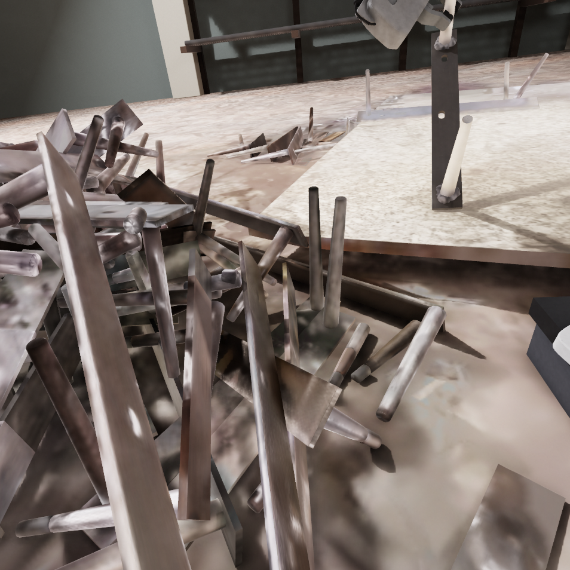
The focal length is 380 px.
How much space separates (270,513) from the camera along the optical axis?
0.181m

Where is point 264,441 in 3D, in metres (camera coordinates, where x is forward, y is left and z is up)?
(0.210, 0.012, -0.088)

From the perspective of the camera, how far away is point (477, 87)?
208.9cm

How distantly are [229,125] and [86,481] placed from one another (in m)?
1.865

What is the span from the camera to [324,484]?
279 millimetres

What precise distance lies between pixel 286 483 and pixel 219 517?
0.059m

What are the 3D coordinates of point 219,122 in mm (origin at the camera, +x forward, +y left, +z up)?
(2029, 350, 856)

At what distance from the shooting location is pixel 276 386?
276 millimetres

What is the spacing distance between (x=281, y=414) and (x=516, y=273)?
40.3 cm

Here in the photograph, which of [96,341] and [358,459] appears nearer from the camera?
[96,341]

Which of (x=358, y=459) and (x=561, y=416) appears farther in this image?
(x=561, y=416)

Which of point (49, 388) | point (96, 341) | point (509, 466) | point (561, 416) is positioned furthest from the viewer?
point (561, 416)

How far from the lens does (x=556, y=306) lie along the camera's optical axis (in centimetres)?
32.2

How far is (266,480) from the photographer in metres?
0.194

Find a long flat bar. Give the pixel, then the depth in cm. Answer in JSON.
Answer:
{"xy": [156, 541], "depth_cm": 13.3}

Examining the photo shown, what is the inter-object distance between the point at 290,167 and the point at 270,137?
0.477 metres

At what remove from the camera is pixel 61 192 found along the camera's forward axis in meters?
0.239

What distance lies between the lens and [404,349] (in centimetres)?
39.9
